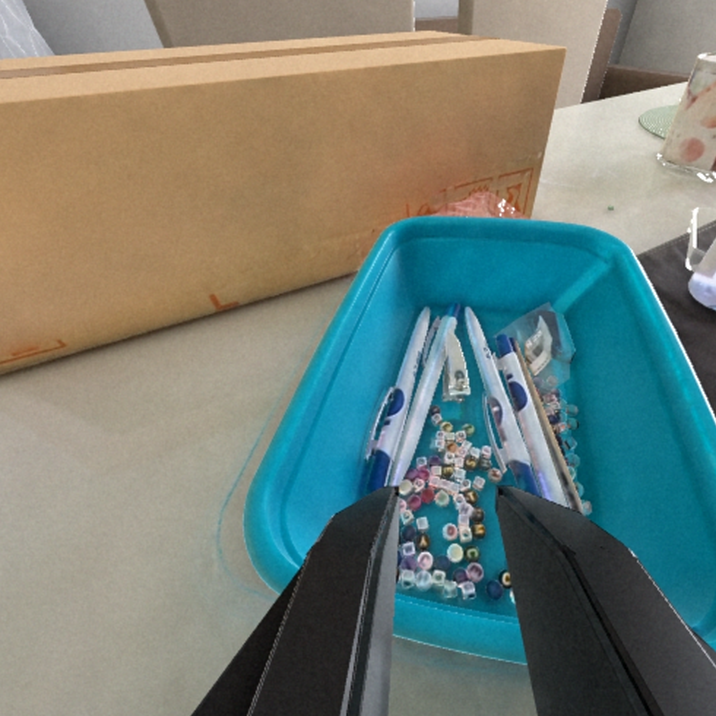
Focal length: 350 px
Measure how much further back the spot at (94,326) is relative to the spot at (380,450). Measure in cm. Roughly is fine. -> Roughly 11 cm.
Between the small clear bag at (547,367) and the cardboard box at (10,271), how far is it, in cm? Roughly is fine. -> It comes to 32 cm.
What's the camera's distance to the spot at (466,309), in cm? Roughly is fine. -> About 24 cm.
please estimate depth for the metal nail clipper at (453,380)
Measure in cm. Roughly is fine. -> 19 cm from the camera.
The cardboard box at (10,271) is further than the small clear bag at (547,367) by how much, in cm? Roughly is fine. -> About 5 cm.
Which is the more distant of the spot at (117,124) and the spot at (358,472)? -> That would be the spot at (117,124).
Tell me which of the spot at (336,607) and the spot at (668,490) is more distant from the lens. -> The farther one is the spot at (668,490).
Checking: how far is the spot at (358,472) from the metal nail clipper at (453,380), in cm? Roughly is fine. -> The distance is about 7 cm.
